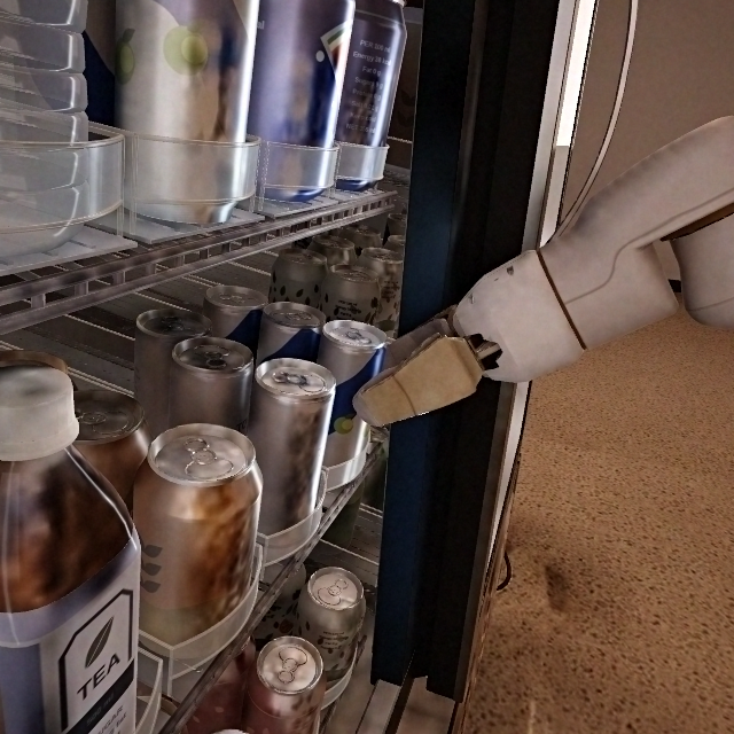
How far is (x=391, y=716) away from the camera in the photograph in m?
0.64

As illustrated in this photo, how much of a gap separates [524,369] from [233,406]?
19.4cm

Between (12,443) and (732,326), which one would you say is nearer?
(12,443)

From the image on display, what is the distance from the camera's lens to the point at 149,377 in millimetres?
410

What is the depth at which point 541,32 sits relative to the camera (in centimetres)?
44.0

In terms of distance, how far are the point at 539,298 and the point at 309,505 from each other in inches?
8.10

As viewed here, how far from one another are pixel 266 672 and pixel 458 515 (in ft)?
0.78

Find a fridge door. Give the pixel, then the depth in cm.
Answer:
[509, 154], 47.6 cm

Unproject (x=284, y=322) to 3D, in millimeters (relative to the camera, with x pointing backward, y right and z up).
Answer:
(-455, -63, 34)

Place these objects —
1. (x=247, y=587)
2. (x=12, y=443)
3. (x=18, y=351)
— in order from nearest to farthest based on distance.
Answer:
(x=12, y=443)
(x=247, y=587)
(x=18, y=351)

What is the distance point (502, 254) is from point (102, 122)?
0.34 meters

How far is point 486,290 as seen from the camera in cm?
39.7

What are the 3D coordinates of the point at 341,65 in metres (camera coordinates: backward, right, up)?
(-0.313, -0.014, 0.160)

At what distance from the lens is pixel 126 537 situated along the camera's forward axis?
214 mm

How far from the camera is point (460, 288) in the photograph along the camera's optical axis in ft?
1.76

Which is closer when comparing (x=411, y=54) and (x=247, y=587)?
(x=247, y=587)

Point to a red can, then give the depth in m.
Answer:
(289, 678), 0.473 m

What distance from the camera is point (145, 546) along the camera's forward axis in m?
0.30

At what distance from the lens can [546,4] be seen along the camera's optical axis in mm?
433
